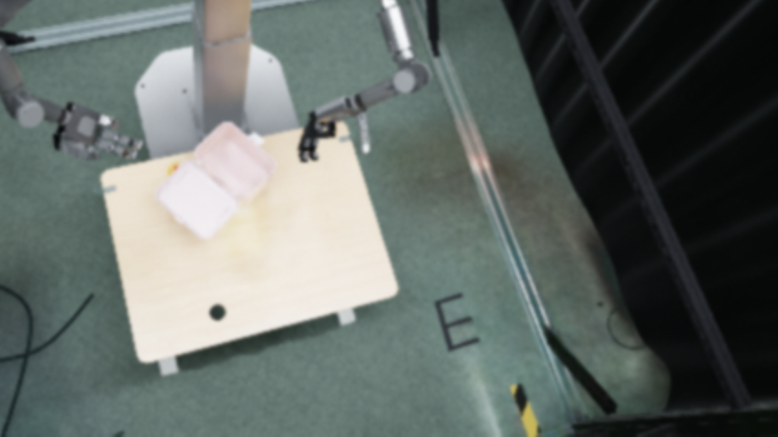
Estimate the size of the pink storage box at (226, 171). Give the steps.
Actual size: about 34.7 cm
Opposite edges: (178, 220), (260, 138)
Apparent size = sqrt((260 - 178)^2 + (220 - 138)^2) = 116 px
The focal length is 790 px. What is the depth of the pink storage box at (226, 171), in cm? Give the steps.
Distance = focal length * actual size / apparent size = 790 * 34.7 / 116 = 236.3 cm
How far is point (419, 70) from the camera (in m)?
2.02
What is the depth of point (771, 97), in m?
1.99
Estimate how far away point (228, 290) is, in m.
2.33
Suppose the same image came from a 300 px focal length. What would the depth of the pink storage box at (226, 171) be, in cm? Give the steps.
Distance = focal length * actual size / apparent size = 300 * 34.7 / 116 = 89.7 cm
